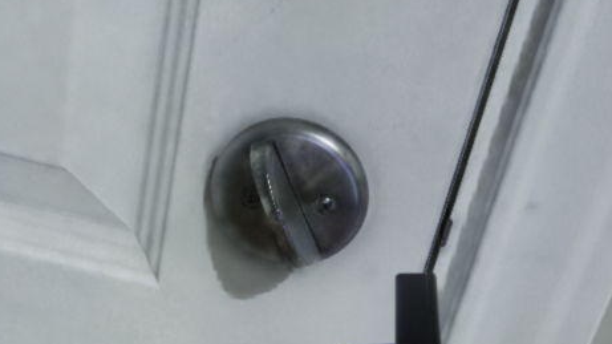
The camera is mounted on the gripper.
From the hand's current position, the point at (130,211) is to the left.
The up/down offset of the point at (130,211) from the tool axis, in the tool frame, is 3.8 cm down.
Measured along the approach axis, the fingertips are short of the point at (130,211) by 19.3 cm.
